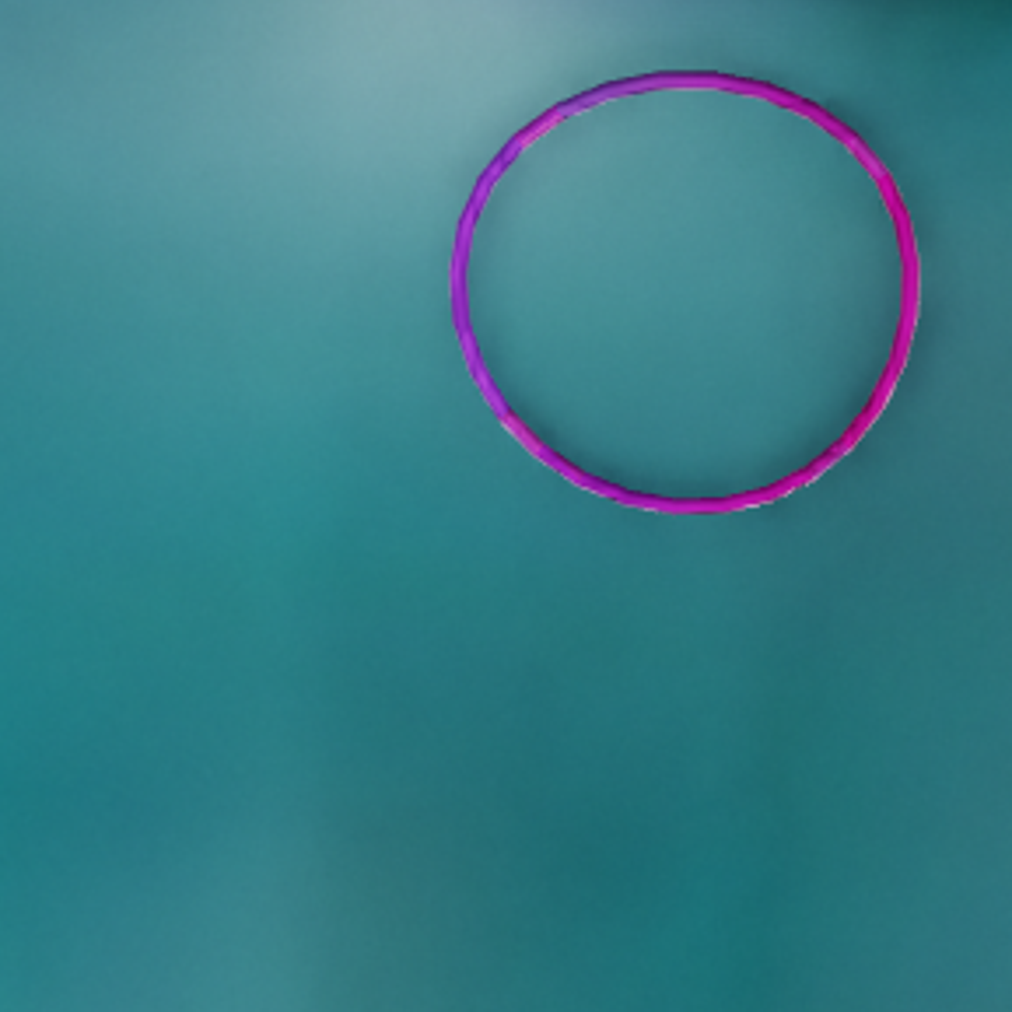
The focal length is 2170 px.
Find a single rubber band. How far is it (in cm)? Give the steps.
Position in the image: (477, 194)
Endpoints: (449, 292), (920, 292)
Apparent size = 920 - 449 = 471 px
Actual size ≈ 3.4 cm
Depth = focal length × actual size / apparent size = 2170 × 3.4 / 471 = 15.7 cm
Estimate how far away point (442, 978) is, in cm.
17.7
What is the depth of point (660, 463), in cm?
16.4
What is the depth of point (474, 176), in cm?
15.7
